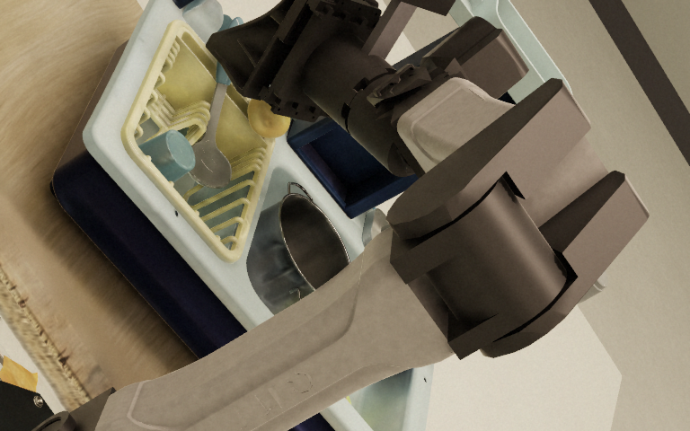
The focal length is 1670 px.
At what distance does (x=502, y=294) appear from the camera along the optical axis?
0.848 metres

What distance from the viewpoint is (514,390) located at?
5.964ft

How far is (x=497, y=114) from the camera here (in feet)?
3.214

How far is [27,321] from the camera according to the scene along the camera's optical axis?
1.125 metres

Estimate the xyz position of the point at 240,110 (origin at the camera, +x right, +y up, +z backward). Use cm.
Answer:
(-8.2, 8.2, -131.2)

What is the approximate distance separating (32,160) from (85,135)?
95 millimetres

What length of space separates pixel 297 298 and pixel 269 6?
0.533 m

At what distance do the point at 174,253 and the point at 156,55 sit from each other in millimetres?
156

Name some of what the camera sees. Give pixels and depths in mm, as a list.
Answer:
- yellow dish rack (183, 101): 1309 mm

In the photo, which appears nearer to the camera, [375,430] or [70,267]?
[70,267]

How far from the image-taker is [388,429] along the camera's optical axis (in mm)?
1333

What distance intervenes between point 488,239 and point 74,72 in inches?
22.38

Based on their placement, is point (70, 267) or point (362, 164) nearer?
point (70, 267)

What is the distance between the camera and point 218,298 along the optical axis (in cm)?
119.0

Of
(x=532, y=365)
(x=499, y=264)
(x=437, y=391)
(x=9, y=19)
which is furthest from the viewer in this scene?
(x=532, y=365)

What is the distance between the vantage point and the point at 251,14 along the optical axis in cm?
168.4

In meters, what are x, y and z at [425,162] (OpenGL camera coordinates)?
(0.051, 0.034, -1.052)

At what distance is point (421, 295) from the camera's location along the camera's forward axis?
0.865 meters
